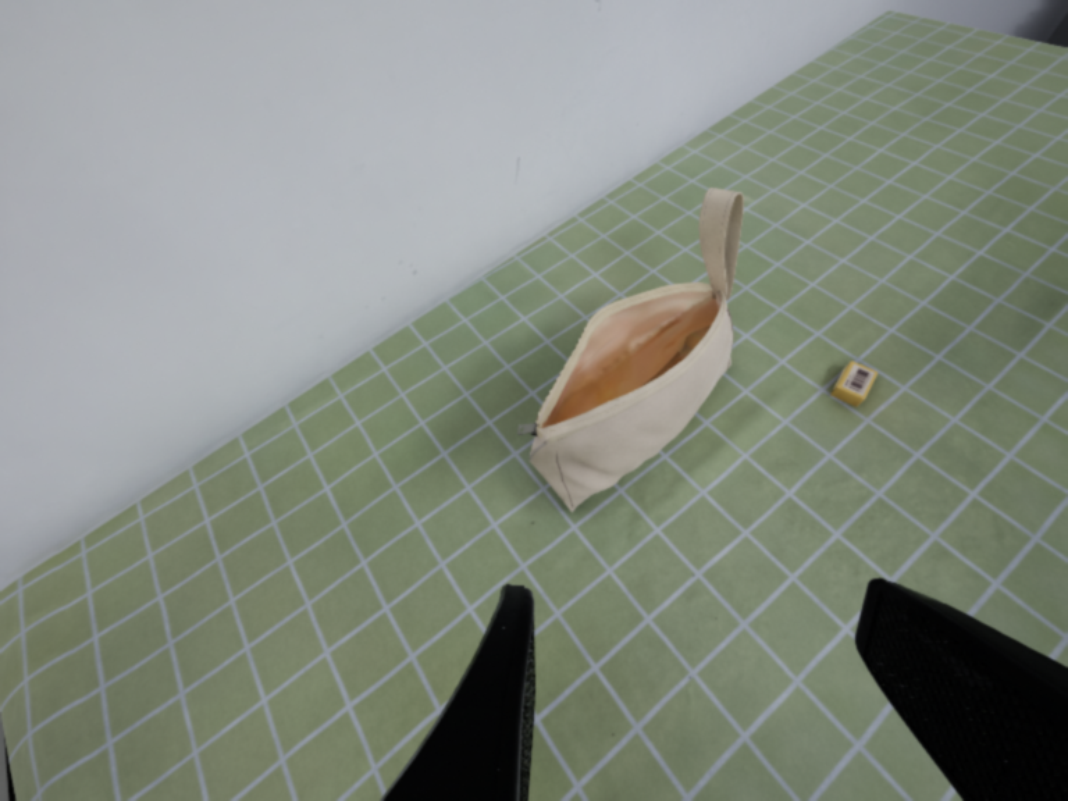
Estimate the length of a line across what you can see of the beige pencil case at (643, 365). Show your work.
Real span ≈ 20.2 cm
Edge pixels: (543, 476), (736, 264)
Apparent span = sqrt((736 - 543)^2 + (476 - 264)^2) = 287 px
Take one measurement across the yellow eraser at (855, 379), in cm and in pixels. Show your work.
Real span ≈ 3.5 cm
Edge pixels: (845, 401), (863, 365)
Apparent span = sqrt((863 - 845)^2 + (401 - 365)^2) = 40 px
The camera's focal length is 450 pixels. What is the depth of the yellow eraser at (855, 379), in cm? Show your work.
Depth = focal length * real span / apparent span = 450 * 3.5 / 40 = 39.4 cm
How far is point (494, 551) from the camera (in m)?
0.338
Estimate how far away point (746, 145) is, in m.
0.574
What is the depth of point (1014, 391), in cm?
36.0
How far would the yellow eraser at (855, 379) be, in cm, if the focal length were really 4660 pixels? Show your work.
Depth = focal length * real span / apparent span = 4660 * 3.5 / 40 = 407.8 cm
